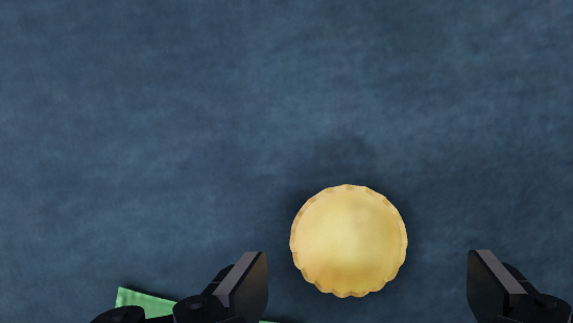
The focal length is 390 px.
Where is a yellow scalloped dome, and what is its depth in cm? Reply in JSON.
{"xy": [349, 232], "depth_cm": 17.5}
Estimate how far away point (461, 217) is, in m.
0.17
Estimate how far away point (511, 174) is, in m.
0.17
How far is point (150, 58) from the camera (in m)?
0.17
